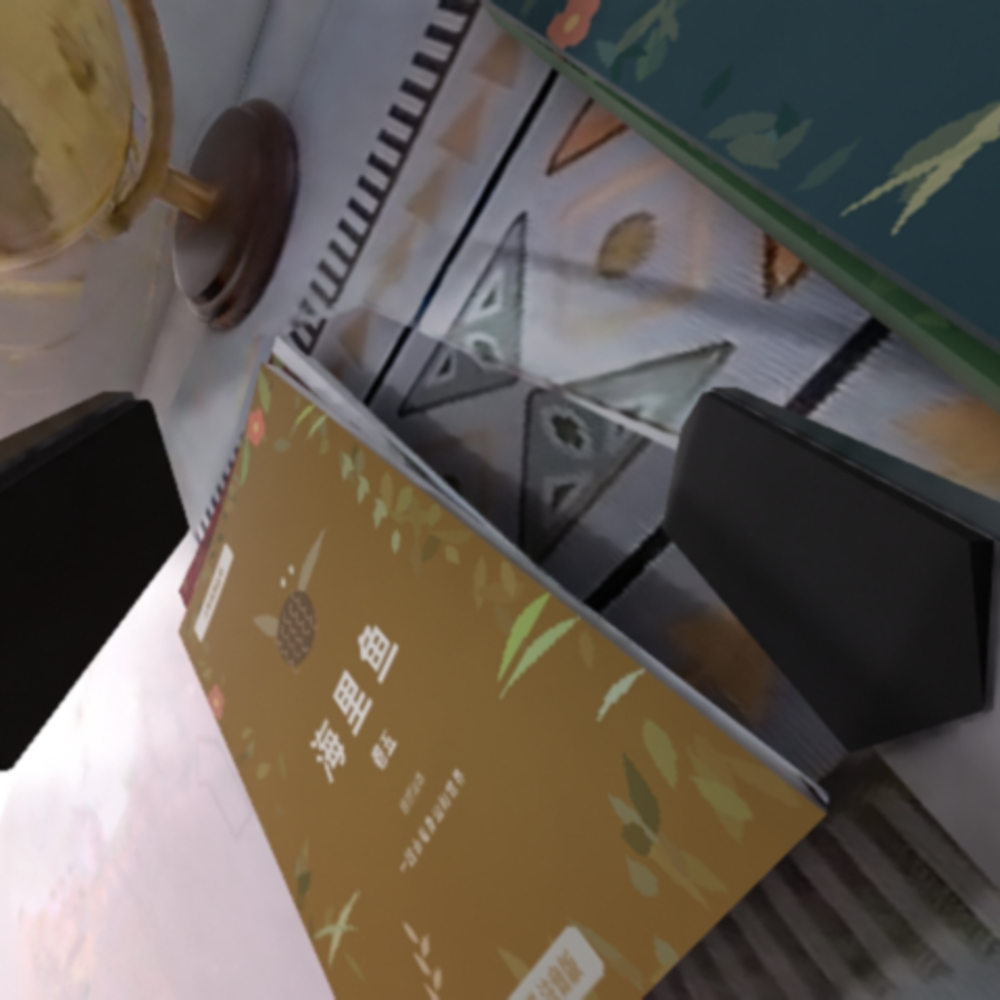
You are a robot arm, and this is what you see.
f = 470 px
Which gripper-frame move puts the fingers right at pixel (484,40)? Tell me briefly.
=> 28 millimetres right, 97 millimetres up and 183 millimetres forward, gripper frame.
